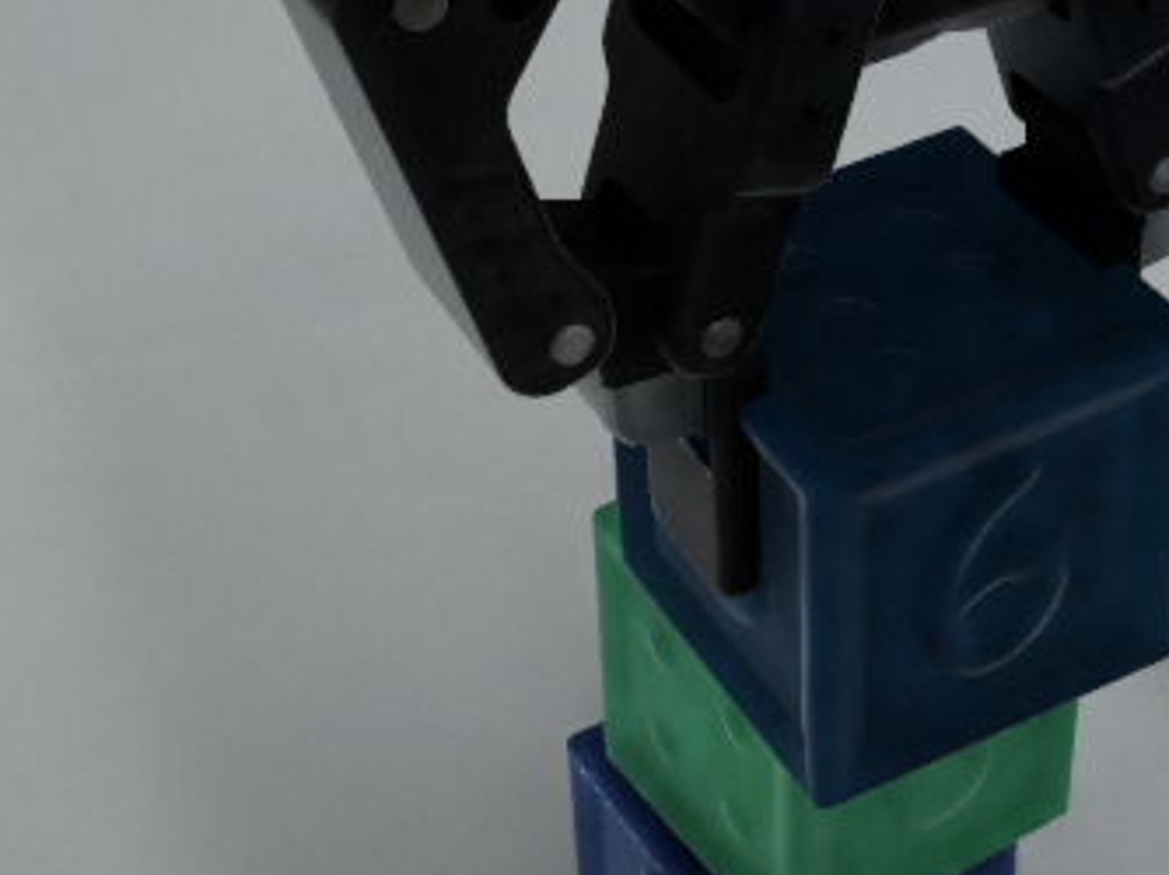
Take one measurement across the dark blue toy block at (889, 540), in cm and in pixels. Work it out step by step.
Actual size ≈ 7.4 cm
Opposite edges: (742, 715), (1124, 262)
Apparent size = √((1124 − 742)² + (715 − 262)²) = 593 px
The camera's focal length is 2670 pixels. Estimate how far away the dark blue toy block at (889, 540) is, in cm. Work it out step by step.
Depth = focal length × actual size ÷ apparent size = 2670 × 7.4 ÷ 593 = 33.3 cm
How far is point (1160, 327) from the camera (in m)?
0.314
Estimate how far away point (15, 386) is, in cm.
69.4
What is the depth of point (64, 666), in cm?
60.9
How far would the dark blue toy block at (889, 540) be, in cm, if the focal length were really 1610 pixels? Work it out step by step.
Depth = focal length × actual size ÷ apparent size = 1610 × 7.4 ÷ 593 = 20.1 cm
